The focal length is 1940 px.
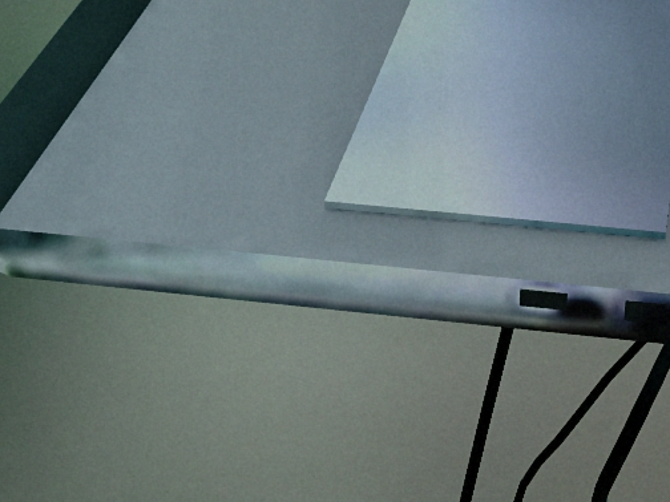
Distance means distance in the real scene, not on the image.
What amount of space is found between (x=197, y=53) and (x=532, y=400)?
4.597 ft

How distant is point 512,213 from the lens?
0.623 m

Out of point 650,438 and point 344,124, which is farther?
point 650,438

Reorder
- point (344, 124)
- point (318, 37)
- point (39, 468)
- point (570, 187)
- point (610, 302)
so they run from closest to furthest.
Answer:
point (610, 302), point (570, 187), point (344, 124), point (318, 37), point (39, 468)

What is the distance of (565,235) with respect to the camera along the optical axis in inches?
24.27

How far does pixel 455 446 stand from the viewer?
2016 millimetres

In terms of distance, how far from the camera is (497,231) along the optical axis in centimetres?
61.9

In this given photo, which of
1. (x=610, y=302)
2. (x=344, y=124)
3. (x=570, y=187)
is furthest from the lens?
(x=344, y=124)

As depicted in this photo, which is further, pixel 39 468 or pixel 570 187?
pixel 39 468

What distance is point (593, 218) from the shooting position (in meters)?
0.619

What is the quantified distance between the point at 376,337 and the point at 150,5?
143.0 cm

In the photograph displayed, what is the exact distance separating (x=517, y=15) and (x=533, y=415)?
134.8 centimetres

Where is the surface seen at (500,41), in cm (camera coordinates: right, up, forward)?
(6.3, 7.9, 73.3)

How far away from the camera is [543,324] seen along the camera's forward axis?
603mm

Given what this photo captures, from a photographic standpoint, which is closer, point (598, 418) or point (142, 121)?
point (142, 121)

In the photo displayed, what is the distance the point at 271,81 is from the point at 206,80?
0.024 m

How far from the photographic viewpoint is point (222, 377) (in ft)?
6.934

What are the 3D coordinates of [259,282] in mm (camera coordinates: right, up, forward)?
(-24, -10, 616)

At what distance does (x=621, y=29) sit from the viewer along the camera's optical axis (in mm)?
741

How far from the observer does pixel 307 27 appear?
0.755m

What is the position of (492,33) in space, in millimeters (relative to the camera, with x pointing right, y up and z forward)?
(60, 83, 740)

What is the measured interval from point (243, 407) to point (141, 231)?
1455 millimetres

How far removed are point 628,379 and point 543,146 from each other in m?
1.501
